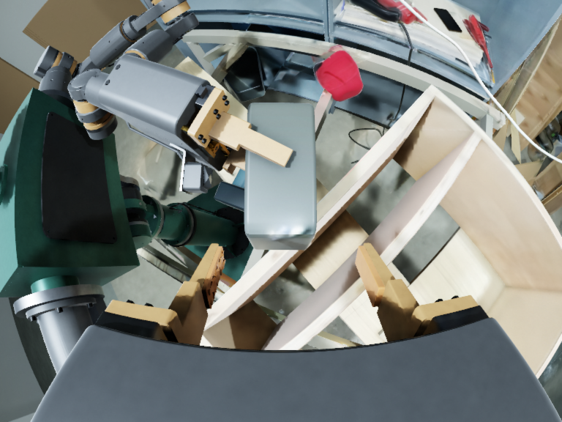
the light plywood box seen at (522, 235) depth estimate ... 310 millimetres.
the black phone seen at (449, 24) distance to camera ... 558 millimetres.
the point at (527, 290) range from camera ... 356 millimetres.
depth at the point at (268, 199) ... 171 millimetres.
